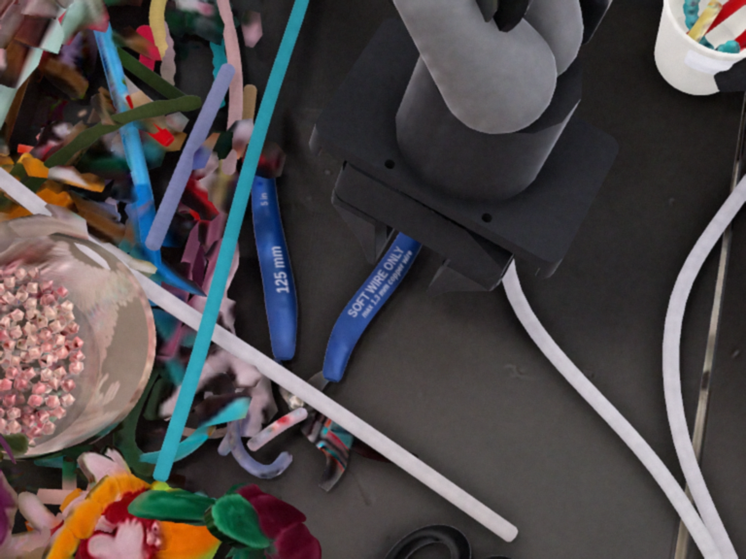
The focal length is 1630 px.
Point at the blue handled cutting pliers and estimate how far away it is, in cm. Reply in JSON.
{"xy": [276, 310], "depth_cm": 69.7}
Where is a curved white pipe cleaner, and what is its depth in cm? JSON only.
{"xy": [710, 546], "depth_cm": 67.4}
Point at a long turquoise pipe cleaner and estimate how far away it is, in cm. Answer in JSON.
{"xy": [283, 64], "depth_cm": 71.8}
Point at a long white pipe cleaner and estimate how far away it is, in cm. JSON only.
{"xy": [278, 375], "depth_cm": 67.6}
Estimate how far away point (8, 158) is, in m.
0.70
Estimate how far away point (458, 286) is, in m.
0.63
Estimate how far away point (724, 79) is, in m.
0.72
